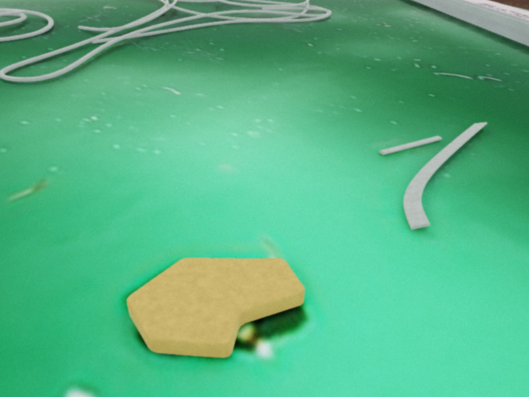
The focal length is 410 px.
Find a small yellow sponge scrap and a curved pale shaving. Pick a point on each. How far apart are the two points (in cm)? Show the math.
Small yellow sponge scrap: at (253, 289), depth: about 14.0 cm
Curved pale shaving: at (413, 202), depth: about 19.5 cm
Gap across the image: about 8.2 cm
Depth gap = 19.5 - 14.0 = 5.5 cm
Distance = sqrt(gap across the image^2 + depth gap^2) = sqrt(8.2^2 + 5.5^2) = 9.9 cm
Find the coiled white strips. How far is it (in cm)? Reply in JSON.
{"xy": [59, 72], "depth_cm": 35.5}
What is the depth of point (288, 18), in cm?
60.1
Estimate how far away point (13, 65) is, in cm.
37.2
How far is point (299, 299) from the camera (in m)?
0.142
